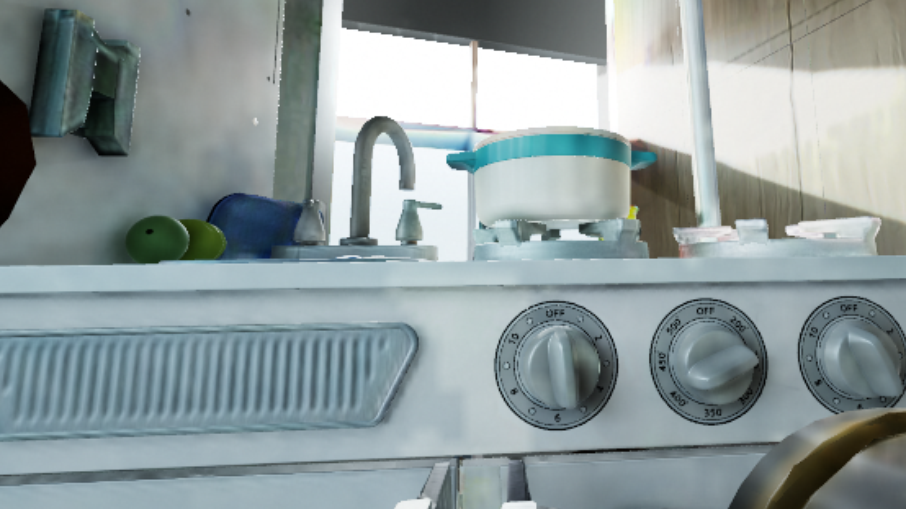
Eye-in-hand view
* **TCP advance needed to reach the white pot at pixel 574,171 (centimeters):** 9.9
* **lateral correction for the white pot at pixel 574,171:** right
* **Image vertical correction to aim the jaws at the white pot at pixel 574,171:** up
